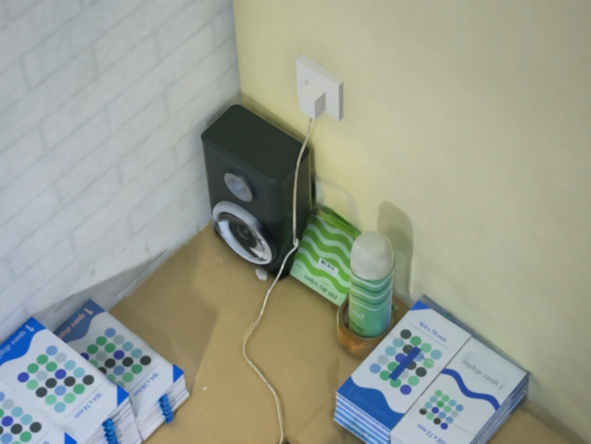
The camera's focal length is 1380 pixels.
Q: How much distance separates the camera from the spot at pixel (524,19)?
A: 1.59 m B: 0.83 m
A: A
Q: How much distance separates the camera from the white cable @ (295,242)?
A: 2.16 m B: 1.09 m
A: A
Q: How much distance separates the camera from the spot at pixel (260,195)?
A: 3.86 m B: 1.21 m C: 6.90 m D: 2.16 m
A: D
Q: How much distance separates the camera from the spot at pixel (548,103)?
A: 0.88 m B: 1.66 m
A: B
Q: How much distance separates the camera from the spot at pixel (400,348)?
A: 4.49 m B: 2.15 m C: 9.38 m
A: B
